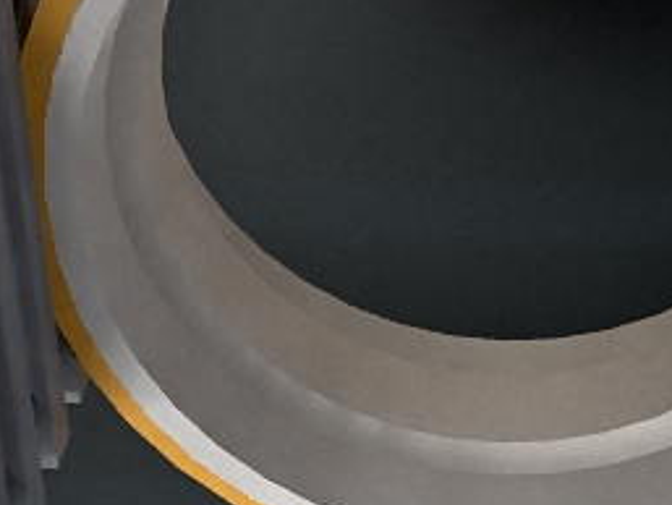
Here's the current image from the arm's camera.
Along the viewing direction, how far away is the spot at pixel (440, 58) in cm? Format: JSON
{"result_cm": 10.5}
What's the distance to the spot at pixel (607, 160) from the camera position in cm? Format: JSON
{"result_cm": 10.7}
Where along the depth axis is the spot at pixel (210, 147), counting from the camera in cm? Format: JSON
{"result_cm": 10.9}
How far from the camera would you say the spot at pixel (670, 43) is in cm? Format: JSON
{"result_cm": 10.3}
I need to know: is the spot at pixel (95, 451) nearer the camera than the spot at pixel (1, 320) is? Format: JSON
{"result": false}
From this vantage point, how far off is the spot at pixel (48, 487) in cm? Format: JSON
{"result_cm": 12.3}
